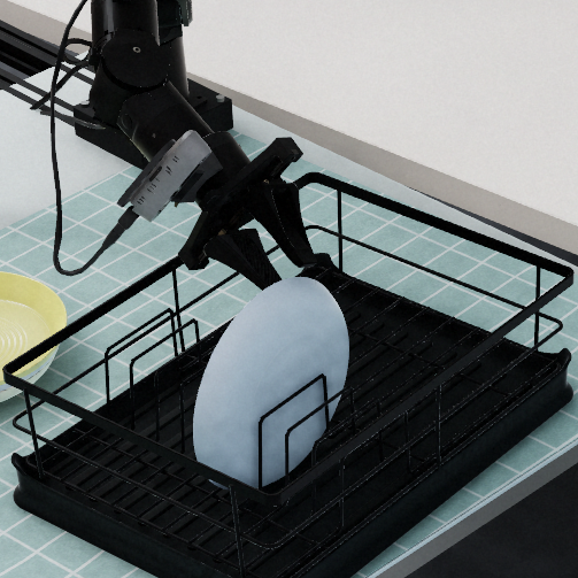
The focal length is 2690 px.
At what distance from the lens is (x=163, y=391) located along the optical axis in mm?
2375

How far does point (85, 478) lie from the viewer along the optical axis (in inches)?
89.41

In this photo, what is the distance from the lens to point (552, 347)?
7.991 feet

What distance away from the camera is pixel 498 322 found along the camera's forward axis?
2475mm

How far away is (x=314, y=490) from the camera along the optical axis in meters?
2.165

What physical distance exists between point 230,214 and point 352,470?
0.240 meters

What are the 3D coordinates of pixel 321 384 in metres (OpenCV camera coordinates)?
(0.027, 0.079, 2.235)

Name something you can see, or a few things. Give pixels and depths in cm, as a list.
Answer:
- pale blue plate (298, 316): 217.4 cm
- black dish rack (271, 500): 205.2 cm

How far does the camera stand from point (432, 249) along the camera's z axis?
2.587 meters

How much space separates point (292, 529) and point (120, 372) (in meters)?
0.305

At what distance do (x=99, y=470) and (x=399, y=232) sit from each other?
18.80 inches

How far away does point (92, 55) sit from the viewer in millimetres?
2275

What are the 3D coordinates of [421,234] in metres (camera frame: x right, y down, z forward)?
(0.128, -0.052, 2.611)

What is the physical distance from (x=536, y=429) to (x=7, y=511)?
18.10 inches

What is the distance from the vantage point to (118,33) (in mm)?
2265
